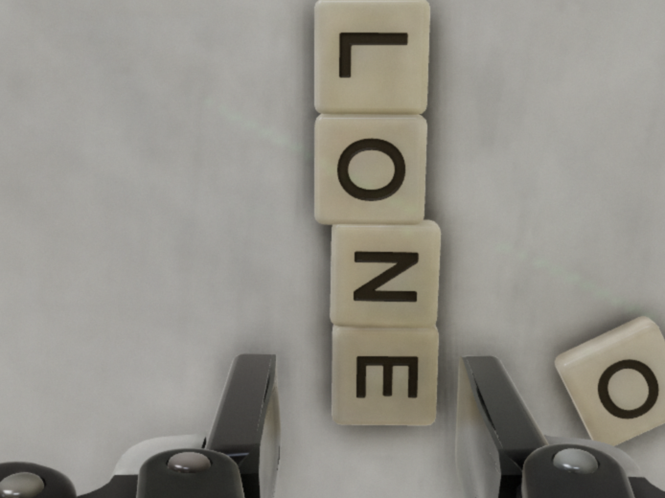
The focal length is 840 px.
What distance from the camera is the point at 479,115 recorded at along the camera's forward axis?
0.149m

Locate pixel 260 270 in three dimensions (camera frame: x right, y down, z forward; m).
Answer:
(-0.013, 0.004, 0.155)

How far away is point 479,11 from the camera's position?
145 millimetres

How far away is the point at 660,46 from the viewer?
0.478 ft

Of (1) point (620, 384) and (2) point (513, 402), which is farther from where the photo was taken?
(1) point (620, 384)

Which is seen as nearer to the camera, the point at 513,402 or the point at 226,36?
the point at 513,402

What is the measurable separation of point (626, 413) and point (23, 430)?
0.114 meters

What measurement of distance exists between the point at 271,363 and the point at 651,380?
7.0 centimetres

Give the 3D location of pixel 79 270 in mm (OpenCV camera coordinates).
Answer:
(-47, 4, 156)

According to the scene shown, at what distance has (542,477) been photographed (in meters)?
0.097

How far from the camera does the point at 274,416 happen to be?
0.125m

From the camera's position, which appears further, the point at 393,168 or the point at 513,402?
the point at 393,168

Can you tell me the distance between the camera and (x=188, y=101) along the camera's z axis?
0.487 feet

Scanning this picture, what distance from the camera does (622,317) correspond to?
0.514 ft

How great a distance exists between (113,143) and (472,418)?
78 millimetres

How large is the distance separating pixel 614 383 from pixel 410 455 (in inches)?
1.59

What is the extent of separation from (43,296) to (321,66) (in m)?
0.067

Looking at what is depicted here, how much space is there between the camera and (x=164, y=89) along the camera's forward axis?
14.8 centimetres

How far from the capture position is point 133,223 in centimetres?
15.4

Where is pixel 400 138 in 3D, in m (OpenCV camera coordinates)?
(0.012, -0.019, 0.144)

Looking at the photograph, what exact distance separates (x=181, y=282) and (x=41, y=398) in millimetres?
36
